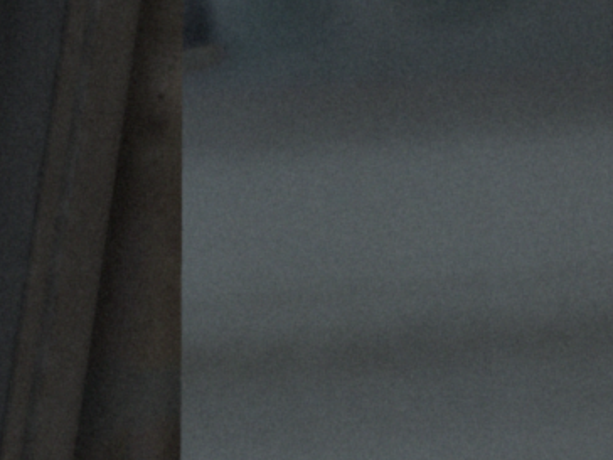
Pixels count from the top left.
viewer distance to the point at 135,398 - 351 mm
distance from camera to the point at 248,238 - 132 mm
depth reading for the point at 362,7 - 134 mm
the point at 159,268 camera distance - 354 mm
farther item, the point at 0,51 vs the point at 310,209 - the point at 0,51
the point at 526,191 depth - 131 mm
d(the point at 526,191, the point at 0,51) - 190 mm
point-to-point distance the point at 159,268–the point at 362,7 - 229 mm
